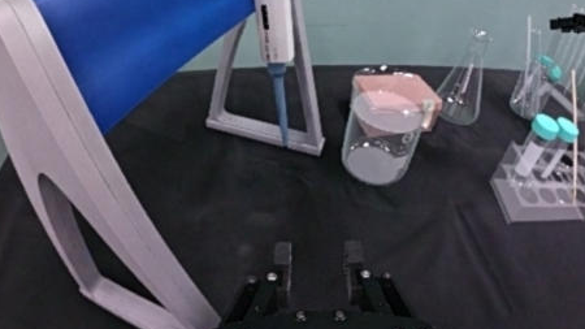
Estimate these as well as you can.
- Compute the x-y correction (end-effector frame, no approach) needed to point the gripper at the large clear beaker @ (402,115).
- It needs 90 mm to the right and 31 mm up.
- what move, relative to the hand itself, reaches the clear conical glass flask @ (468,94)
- Looks like 248 mm to the right, 21 mm up and 336 mm forward.
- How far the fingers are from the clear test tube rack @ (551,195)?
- I'd put it at 411 mm.
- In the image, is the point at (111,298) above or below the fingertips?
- In the image, the point at (111,298) is below the fingertips.
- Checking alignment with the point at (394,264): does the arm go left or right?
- For the point at (394,264), it's right.
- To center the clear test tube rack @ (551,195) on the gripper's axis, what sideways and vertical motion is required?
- The sideways and vertical offset from the gripper's axis to the clear test tube rack @ (551,195) is 348 mm to the right and 88 mm down.
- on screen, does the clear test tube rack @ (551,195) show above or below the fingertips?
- In the 2D image, the clear test tube rack @ (551,195) is above the fingertips.
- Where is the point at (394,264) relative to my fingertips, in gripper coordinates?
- Using the gripper's own axes, the move from the fingertips to the point at (394,264) is 84 mm to the right, 106 mm down and 113 mm forward.
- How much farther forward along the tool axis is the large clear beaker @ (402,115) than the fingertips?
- Around 174 mm to go.
